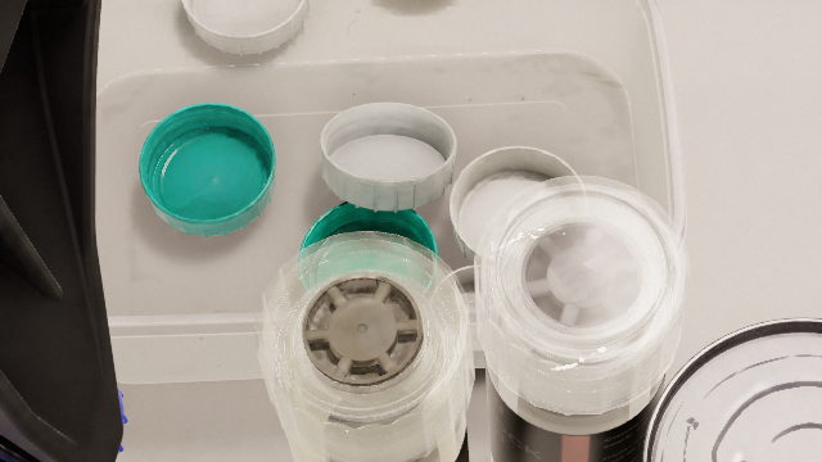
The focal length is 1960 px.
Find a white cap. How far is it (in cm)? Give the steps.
Pixel: (356, 157)
Edges: (321, 152), (454, 161)
Apparent size = √((454 − 321)² + (161 − 152)²) = 133 px
Physical size ≈ 3.9 cm
Depth = focal length × physical size ÷ apparent size = 1960 × 3.9 ÷ 133 = 57.5 cm
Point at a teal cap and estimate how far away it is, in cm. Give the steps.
Pixel: (220, 155)
Edges: (138, 170), (276, 170)
Apparent size = 276 − 138 = 138 px
Physical size ≈ 4.1 cm
Depth = focal length × physical size ÷ apparent size = 1960 × 4.1 ÷ 138 = 58.2 cm
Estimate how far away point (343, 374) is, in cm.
42.1
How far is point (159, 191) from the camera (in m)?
0.588
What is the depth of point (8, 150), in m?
0.306
